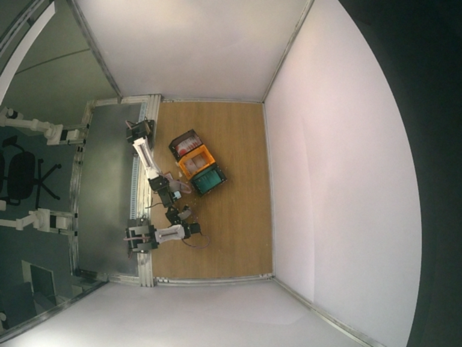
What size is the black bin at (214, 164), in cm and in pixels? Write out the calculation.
Actual size ≈ 18.2 cm
Edge pixels: (194, 188), (221, 171)
Size in pixels = √((221 − 194)² + (188 − 171)²) = 32 px
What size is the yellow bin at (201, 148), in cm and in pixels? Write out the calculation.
Actual size ≈ 18.1 cm
Edge pixels: (182, 170), (209, 152)
Size in pixels = √((209 − 182)² + (170 − 152)²) = 32 px
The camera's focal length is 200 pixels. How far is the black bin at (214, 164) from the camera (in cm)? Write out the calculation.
Distance from the camera = focal length × actual size / size in pixels = 200 × 18.2 / 32 = 113.8 cm
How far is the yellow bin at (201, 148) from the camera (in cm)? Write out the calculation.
Distance from the camera = focal length × actual size / size in pixels = 200 × 18.1 / 32 = 113.1 cm
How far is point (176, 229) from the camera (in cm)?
79.6
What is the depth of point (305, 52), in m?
0.705
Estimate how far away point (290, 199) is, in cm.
94.0
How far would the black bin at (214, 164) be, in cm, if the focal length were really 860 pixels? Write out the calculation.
Distance from the camera = focal length × actual size / size in pixels = 860 × 18.2 / 32 = 489.1 cm
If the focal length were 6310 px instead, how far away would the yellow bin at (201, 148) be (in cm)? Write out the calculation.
Distance from the camera = focal length × actual size / size in pixels = 6310 × 18.1 / 32 = 3569.1 cm
